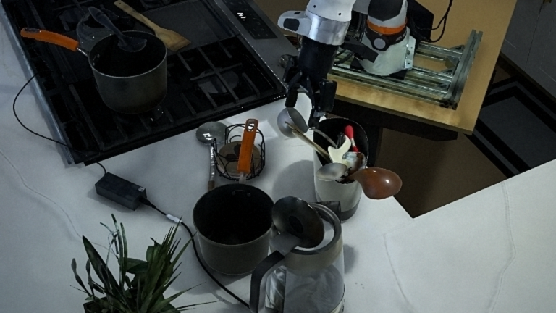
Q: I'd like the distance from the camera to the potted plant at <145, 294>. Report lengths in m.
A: 1.32 meters.
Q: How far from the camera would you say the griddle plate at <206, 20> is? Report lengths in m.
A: 2.27 meters.
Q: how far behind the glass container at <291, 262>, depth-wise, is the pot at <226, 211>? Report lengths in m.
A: 0.32 meters.
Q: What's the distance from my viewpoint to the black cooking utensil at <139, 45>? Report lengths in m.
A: 1.85 meters.
